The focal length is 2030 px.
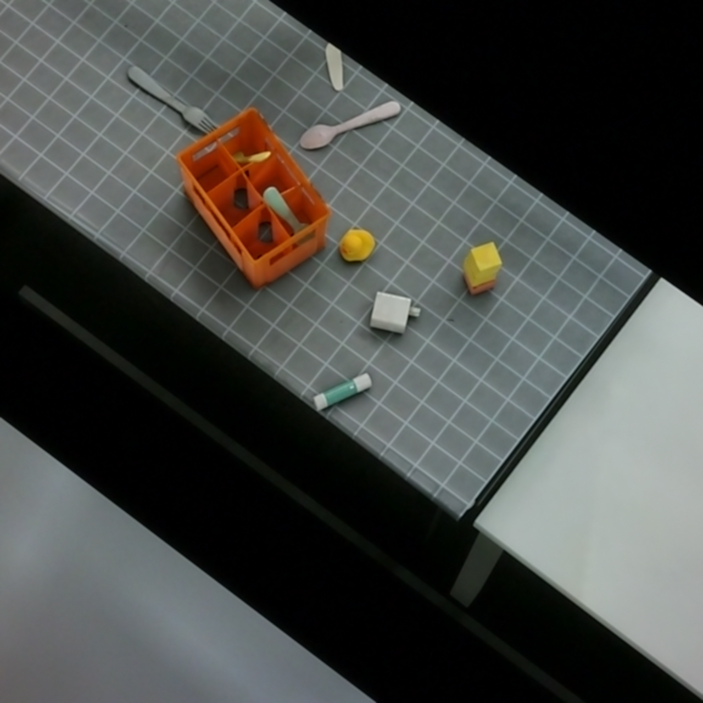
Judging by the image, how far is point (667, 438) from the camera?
2.938 metres

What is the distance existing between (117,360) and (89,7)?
796mm

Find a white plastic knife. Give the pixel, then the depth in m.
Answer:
(336, 72), 3.030 m

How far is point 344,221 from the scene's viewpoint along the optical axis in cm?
297.1

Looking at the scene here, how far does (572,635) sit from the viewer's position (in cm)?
360.4

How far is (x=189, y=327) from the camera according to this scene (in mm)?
3736

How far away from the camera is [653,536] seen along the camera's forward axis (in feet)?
9.508

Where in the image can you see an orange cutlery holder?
(205, 178)

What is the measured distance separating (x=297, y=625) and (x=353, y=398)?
815 mm

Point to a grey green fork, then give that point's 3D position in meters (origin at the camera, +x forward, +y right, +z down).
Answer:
[195, 115], at (2.994, -0.229, -0.347)

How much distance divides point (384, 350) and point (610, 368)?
1.095 ft

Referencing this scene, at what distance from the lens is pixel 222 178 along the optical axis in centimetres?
297.8

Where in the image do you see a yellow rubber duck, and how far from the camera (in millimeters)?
(351,249), 2918 millimeters

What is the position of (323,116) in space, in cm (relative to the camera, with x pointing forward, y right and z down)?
(301.5, -4.1, -34.9)

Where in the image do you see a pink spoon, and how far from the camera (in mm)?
(323, 135), 2994 mm

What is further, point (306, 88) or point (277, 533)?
point (277, 533)

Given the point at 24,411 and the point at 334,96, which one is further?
the point at 24,411

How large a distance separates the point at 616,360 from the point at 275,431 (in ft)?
2.954

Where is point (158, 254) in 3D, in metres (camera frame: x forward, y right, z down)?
(2.949, -0.279, -0.141)

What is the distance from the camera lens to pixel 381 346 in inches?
115.01

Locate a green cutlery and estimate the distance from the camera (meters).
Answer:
(275, 204), 2.848 meters

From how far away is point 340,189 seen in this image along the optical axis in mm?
2984
